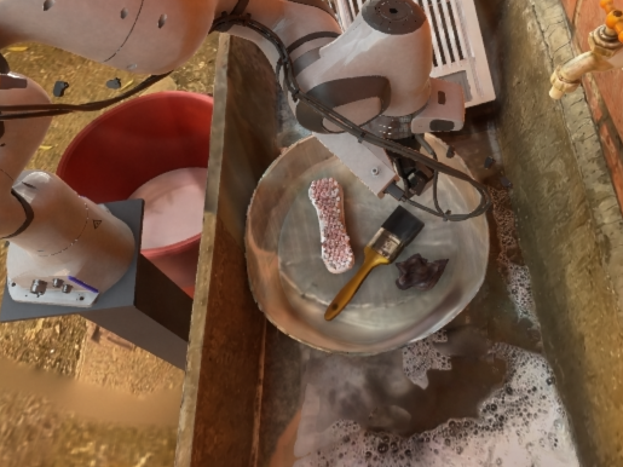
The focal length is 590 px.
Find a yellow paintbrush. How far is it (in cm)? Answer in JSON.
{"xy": [396, 236], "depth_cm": 96.3}
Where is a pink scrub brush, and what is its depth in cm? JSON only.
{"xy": [332, 211], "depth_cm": 97.9}
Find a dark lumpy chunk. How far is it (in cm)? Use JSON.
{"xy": [409, 272], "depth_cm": 91.3}
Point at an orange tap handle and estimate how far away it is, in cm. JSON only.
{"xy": [616, 16], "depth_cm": 58.4}
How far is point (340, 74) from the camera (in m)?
0.634
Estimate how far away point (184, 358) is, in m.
1.527
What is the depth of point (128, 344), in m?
1.792
